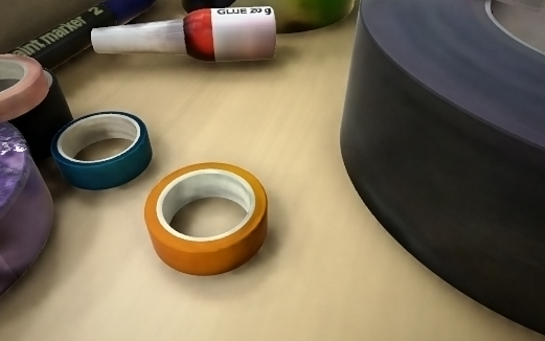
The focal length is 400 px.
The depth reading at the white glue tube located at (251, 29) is 7 inches.
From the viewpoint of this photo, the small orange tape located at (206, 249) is 4 inches away.
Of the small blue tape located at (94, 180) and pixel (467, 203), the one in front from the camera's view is pixel (467, 203).
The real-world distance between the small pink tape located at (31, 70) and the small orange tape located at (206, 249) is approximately 3 inches.
